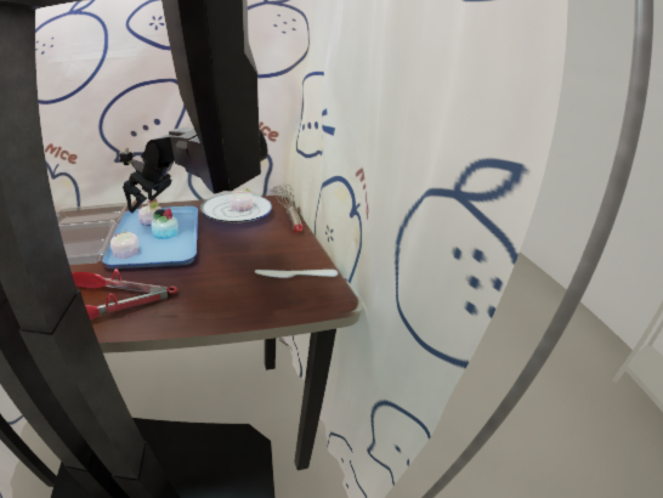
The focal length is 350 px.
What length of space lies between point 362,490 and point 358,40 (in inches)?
40.91

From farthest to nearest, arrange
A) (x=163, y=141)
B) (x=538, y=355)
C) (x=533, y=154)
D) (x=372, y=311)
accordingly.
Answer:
(x=163, y=141), (x=372, y=311), (x=538, y=355), (x=533, y=154)

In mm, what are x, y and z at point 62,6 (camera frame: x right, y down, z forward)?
(-660, -615, 520)

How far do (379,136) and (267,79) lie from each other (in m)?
0.530

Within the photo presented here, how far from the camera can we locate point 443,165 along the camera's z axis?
404 millimetres

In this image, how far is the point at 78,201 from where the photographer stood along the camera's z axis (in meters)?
0.840

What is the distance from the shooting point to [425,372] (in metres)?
0.491

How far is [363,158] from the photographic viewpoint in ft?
2.123

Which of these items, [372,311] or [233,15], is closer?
[233,15]

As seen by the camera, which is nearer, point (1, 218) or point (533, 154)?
point (1, 218)

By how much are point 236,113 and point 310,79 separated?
0.523 meters

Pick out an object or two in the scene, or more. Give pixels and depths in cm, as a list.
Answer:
- white plate [216,209]: 94.5 cm

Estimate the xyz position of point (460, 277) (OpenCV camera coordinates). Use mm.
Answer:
(160, 36, 407)

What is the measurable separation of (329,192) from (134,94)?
0.590 m

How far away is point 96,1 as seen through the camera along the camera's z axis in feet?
1.844

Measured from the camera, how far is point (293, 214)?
0.926m

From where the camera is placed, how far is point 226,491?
0.699 meters

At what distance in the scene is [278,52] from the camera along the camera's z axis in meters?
0.879
